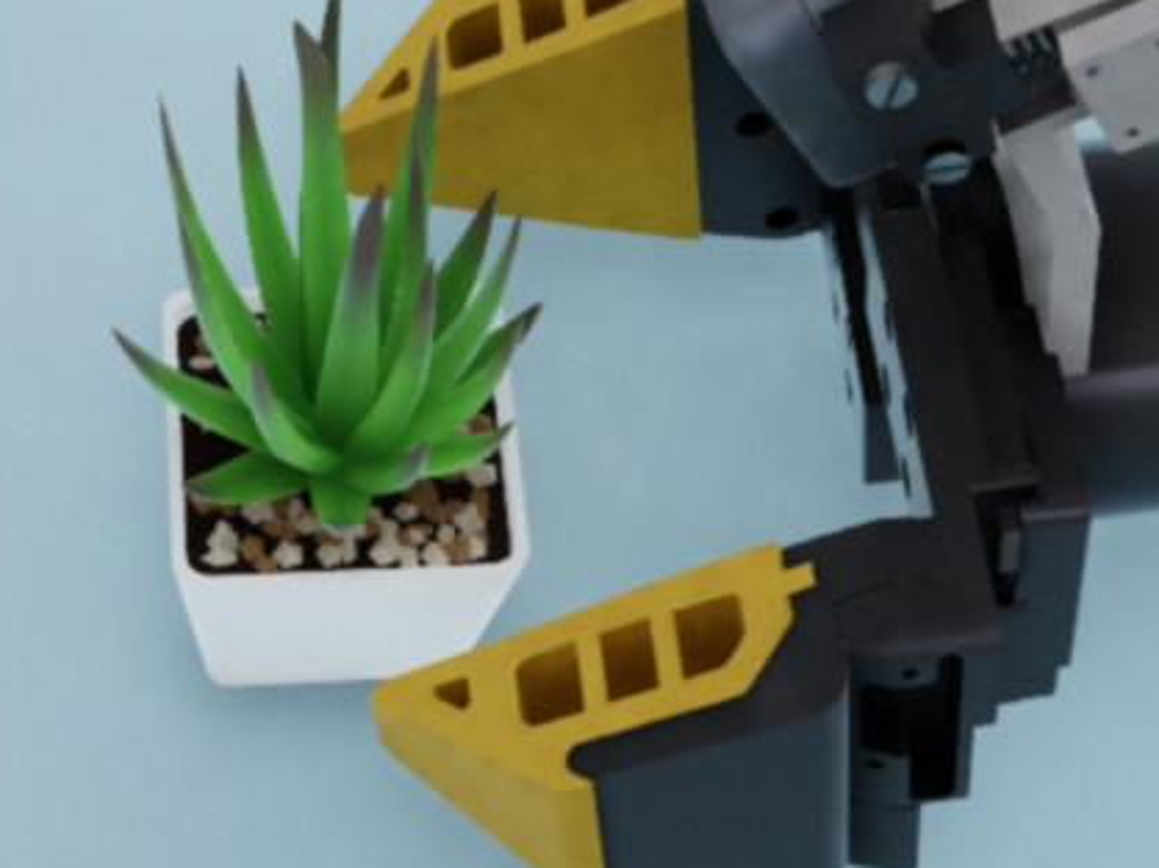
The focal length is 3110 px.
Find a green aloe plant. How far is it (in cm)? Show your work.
Location: (281, 528)
Edges: (144, 377), (506, 284)
Size in pixels = sqrt((506 - 144)^2 + (377 - 284)^2) = 374 px
True size: about 5.1 cm
Distance = focal length * true size / size in pixels = 3110 * 5.1 / 374 = 42.4 cm
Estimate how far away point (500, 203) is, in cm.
50.0
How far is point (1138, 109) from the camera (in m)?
0.38
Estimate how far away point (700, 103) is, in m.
0.49
